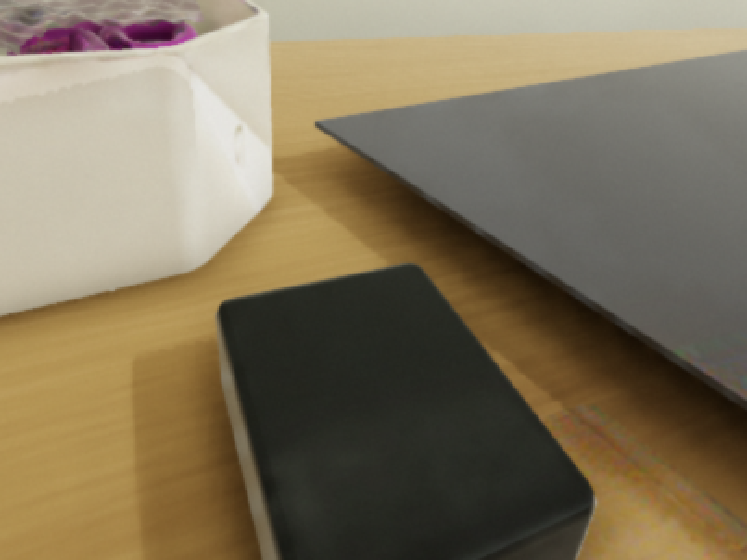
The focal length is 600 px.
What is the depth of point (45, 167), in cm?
12.1
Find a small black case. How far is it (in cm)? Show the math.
Pixel: (410, 455)
Opposite edges: (246, 492), (542, 424)
Apparent span = sqrt((542 - 246)**2 + (492 - 424)**2) = 304 px
True span ~ 4.4 cm
Distance from the camera = focal length * true span / apparent span = 600 * 4.4 / 304 = 8.7 cm
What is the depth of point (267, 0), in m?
0.35
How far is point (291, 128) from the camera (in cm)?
23.8
